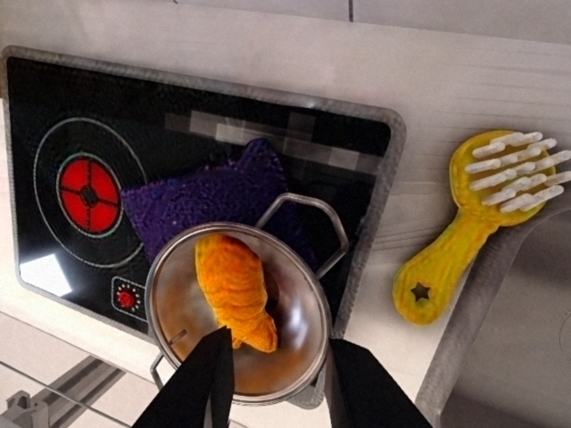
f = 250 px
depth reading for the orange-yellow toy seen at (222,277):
10.8 centimetres
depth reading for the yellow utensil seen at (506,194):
9.6 centimetres
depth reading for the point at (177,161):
15.6 centimetres
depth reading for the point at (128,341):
20.6 centimetres
